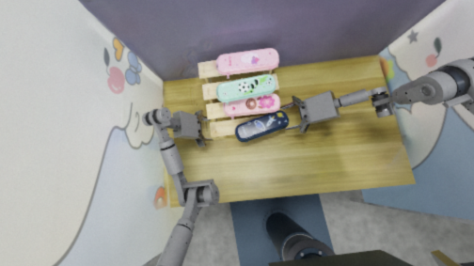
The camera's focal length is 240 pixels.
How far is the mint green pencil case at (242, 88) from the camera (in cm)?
86.8
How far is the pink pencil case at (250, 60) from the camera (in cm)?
83.0
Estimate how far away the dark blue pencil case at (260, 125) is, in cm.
96.9
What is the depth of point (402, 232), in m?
1.495
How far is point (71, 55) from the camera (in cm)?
61.7
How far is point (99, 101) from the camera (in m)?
0.711
